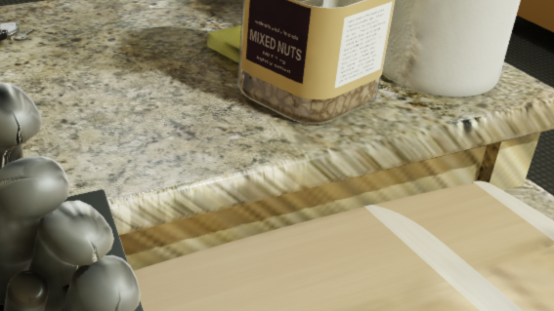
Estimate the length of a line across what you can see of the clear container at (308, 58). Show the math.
Real size ≈ 14.2 cm
Opposite edges: (240, 30), (387, 38)
Size in pixels = √((387 − 240)² + (38 − 30)²) = 147 px
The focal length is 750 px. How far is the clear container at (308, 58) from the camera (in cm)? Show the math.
Depth = focal length × real size ÷ size in pixels = 750 × 14.2 ÷ 147 = 72.4 cm
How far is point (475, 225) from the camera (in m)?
0.77
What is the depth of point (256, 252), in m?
0.72
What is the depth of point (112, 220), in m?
0.44
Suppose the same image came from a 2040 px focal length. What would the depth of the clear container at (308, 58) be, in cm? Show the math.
Depth = focal length × real size ÷ size in pixels = 2040 × 14.2 ÷ 147 = 197.1 cm
